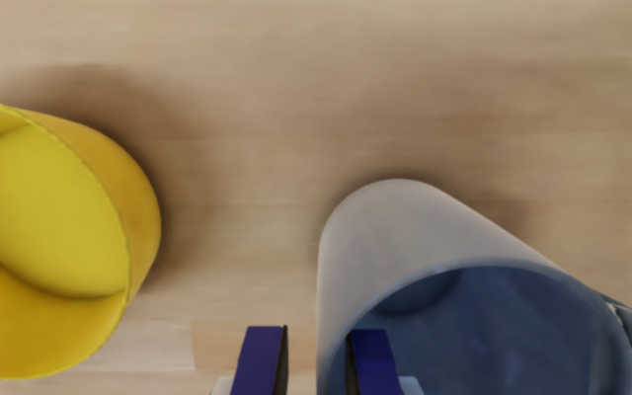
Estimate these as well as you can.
Operator: The spot at pixel <407, 222> is how far from the camera (cm)?
Robot: around 10.5 centimeters
Operator: Is the spot at pixel <91, 351> more remote from the camera than the spot at pixel <572, 333>?
Robot: yes
Operator: Is the gap between the camera and the spot at pixel <510, 370> smaller than 7 centimeters?
Robot: no
Operator: From where the camera is, is the spot at pixel <613, 317> the more distant one compared to the spot at pixel <542, 290>?
Robot: no
Operator: Distance of the spot at pixel <495, 383> from the lens (cm)?
Robot: around 12.6 centimeters
